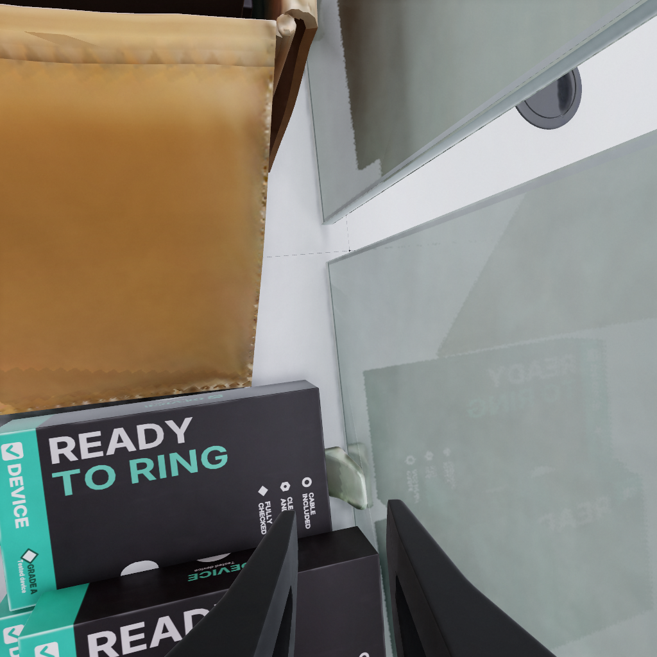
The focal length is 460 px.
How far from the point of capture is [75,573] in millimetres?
278

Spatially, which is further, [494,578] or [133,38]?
[494,578]

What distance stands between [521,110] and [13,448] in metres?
0.451

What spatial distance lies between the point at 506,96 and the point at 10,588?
35.0 centimetres

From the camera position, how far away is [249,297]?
23.2cm

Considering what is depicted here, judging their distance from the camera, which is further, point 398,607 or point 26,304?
point 26,304

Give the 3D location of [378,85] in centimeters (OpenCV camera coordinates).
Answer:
(2.4, -11.8, 22.4)

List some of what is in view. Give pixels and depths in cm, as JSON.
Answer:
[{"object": "black box", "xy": [129, 476], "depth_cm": 28.4}]

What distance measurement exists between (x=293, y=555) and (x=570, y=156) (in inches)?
17.23

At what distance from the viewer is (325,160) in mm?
318

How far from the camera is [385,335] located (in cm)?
25.2

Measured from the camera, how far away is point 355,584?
0.931ft

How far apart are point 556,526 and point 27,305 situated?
0.220m

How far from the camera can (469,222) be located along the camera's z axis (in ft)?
0.542

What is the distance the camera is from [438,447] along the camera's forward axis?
208 mm

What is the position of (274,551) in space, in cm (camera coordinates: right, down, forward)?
(-1.0, 4.0, 8.3)

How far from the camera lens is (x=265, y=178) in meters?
0.178

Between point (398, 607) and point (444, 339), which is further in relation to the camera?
point (444, 339)
